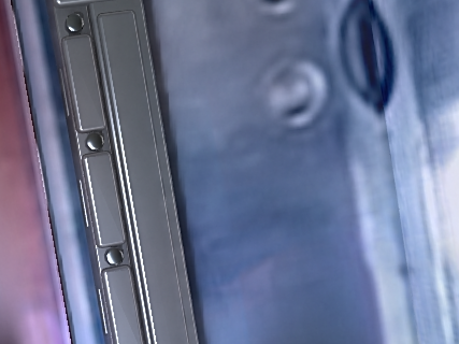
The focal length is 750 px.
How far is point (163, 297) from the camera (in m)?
0.152
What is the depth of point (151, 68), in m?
0.150
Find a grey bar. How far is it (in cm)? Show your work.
Position in the image: (79, 9)
Edge pixels: (92, 274), (184, 258)
Span in pixels = √((184 − 92)² + (274 − 258)²) = 93 px
Actual span ≈ 2.0 cm
Depth = focal length × actual span / span in pixels = 750 × 2.0 / 93 = 16.1 cm
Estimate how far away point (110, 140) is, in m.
0.151
